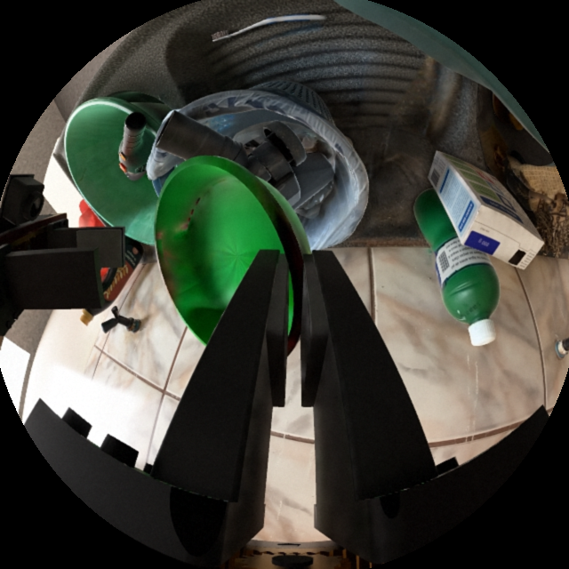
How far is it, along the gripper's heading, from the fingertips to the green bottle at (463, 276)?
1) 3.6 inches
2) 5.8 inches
1) 3.6 inches
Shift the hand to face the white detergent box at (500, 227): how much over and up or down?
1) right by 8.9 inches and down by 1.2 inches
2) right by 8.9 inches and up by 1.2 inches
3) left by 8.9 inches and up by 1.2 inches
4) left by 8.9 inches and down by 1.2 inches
2) right by 8.9 inches and up by 1.2 inches
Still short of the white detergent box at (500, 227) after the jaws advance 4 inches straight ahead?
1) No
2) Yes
1) No
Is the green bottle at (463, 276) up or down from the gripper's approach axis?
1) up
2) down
2) down
